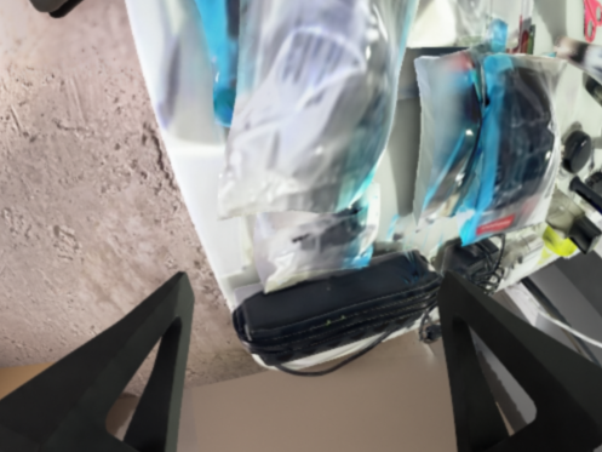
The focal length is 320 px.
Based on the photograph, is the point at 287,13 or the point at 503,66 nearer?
the point at 287,13

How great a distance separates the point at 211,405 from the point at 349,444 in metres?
0.825

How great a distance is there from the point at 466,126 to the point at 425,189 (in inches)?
2.44

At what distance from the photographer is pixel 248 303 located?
263mm

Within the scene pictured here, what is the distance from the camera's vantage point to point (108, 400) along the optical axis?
0.053 m

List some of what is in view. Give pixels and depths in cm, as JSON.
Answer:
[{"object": "black power strip", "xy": [357, 308], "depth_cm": 25.1}, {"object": "black round container", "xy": [575, 155], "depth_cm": 27.9}]

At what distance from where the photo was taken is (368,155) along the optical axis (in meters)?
0.163

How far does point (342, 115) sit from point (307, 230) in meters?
0.107

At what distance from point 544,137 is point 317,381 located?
184.2 centimetres

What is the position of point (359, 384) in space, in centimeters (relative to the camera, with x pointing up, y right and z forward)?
(-91.7, 33.5, 168.5)

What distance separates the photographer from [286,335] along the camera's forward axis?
0.242 meters

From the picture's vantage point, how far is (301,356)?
0.961 ft

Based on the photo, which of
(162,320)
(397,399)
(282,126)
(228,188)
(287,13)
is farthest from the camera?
(397,399)

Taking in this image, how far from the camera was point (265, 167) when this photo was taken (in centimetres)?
15.3

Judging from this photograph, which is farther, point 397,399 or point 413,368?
point 413,368

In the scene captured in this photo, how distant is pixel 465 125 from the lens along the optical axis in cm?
18.6

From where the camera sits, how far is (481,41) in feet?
0.544

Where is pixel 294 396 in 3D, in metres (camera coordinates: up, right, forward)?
(-0.980, -0.035, 1.669)
